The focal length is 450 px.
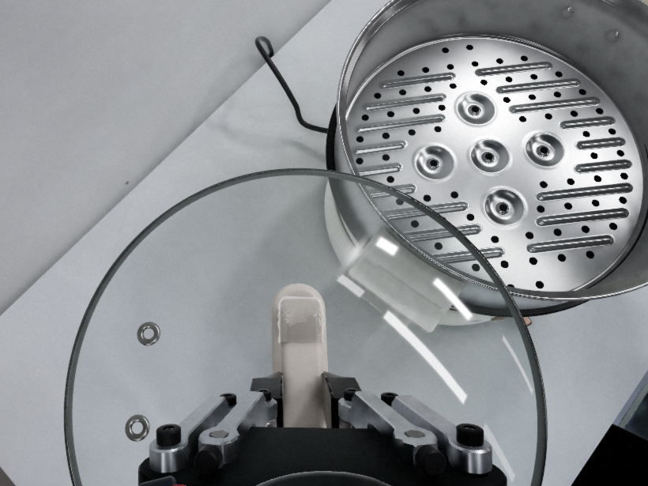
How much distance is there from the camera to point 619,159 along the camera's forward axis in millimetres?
451

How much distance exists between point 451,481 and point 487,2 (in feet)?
1.493

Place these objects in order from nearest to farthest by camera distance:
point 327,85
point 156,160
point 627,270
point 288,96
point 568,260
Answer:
point 627,270 < point 568,260 < point 288,96 < point 156,160 < point 327,85

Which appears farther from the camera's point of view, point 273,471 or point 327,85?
point 327,85

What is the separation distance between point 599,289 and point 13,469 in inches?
22.68

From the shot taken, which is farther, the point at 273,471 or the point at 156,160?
the point at 156,160

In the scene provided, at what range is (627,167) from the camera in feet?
1.474

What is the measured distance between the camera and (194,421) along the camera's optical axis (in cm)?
12.5

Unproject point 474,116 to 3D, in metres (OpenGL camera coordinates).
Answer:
(0.140, 0.121, -0.455)

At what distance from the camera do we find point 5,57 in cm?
31.6

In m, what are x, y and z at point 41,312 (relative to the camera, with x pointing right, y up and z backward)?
(-0.339, -0.083, -0.494)

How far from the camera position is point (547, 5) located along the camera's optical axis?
1.463 ft

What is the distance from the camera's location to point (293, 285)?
0.261m

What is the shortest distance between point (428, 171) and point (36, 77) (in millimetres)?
354

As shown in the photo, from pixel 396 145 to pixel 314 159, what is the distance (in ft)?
0.563

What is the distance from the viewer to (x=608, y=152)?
45.2cm

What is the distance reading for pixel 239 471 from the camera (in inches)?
4.35
